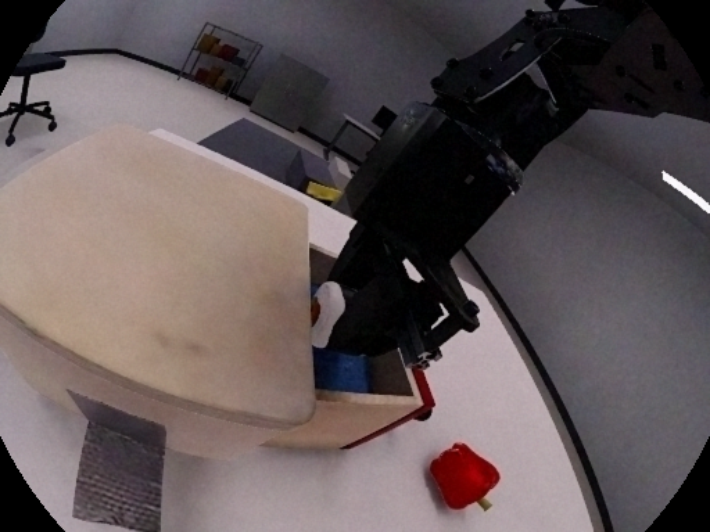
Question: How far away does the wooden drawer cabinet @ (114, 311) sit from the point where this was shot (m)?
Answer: 0.06 m

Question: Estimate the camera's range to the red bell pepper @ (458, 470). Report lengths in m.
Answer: 0.17 m

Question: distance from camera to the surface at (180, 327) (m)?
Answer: 0.07 m

